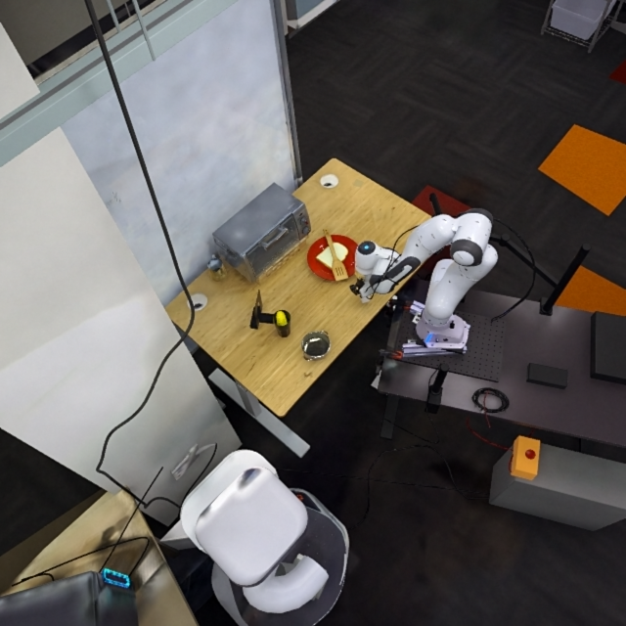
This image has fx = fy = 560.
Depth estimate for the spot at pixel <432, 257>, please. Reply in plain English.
The spot at pixel <432, 257> lies at roughly 3.61 m from the camera.
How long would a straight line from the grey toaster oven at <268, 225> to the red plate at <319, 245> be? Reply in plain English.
Between the grey toaster oven at <268, 225> and the red plate at <319, 245>, the distance is 0.32 m.
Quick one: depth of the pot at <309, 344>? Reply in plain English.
From where the picture was taken, the pot at <309, 344> is about 2.41 m away.
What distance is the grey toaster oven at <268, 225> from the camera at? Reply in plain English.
Measured from the camera, the grey toaster oven at <268, 225> is 2.43 m away.
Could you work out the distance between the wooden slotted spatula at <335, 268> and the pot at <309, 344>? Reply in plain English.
Between the wooden slotted spatula at <335, 268> and the pot at <309, 344>, the distance is 0.40 m.
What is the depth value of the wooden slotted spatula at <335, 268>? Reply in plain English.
The photo places the wooden slotted spatula at <335, 268> at a depth of 2.57 m.
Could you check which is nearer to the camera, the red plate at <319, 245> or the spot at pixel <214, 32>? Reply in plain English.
Between the spot at pixel <214, 32> and the red plate at <319, 245>, the nearer to the camera turns out to be the spot at pixel <214, 32>.
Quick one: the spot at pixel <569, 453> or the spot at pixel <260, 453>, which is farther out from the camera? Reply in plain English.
From the camera's viewpoint, the farther of the spot at pixel <260, 453> and the spot at pixel <569, 453> is the spot at pixel <260, 453>.
